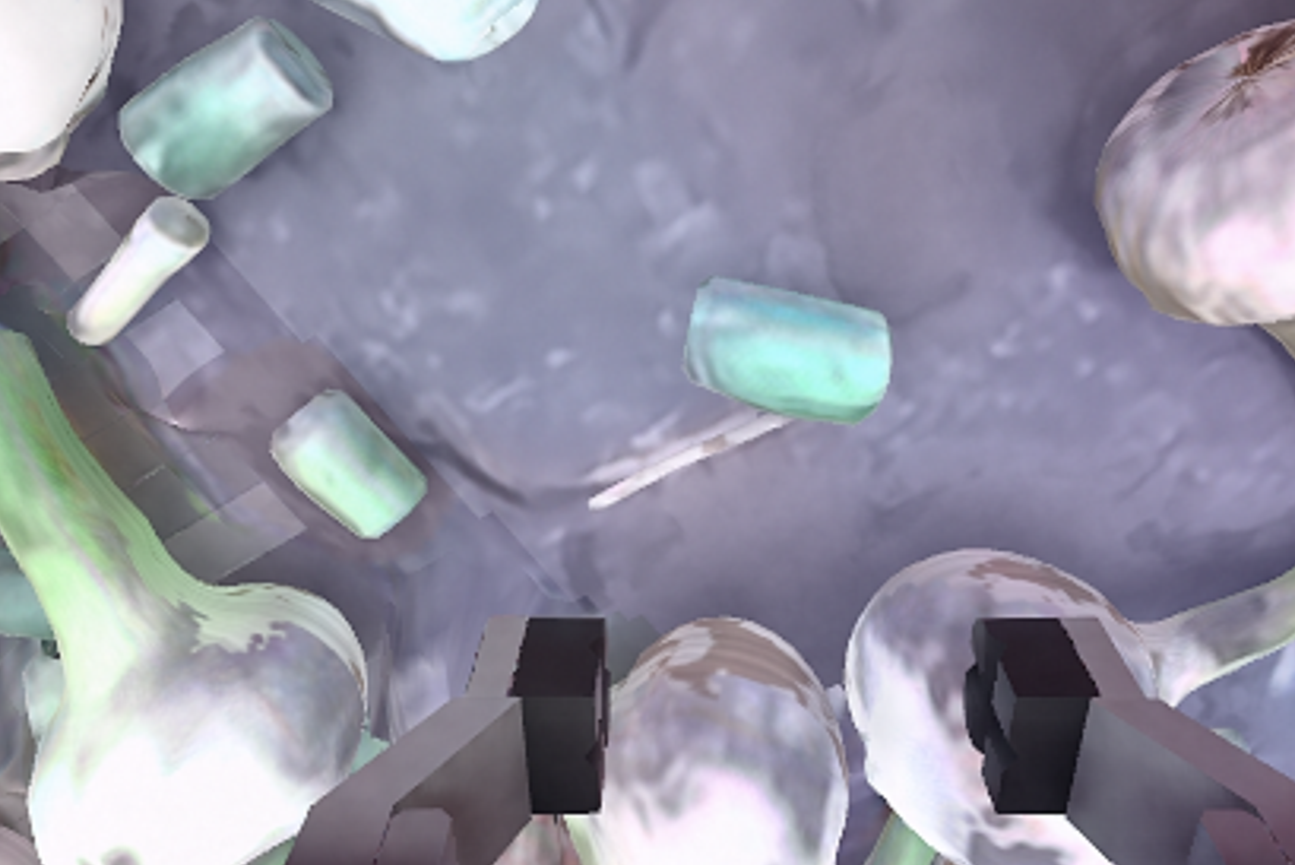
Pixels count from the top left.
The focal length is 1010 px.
How long is the cut stalk at (242, 109) at its longest point (m)?
~0.034 metres

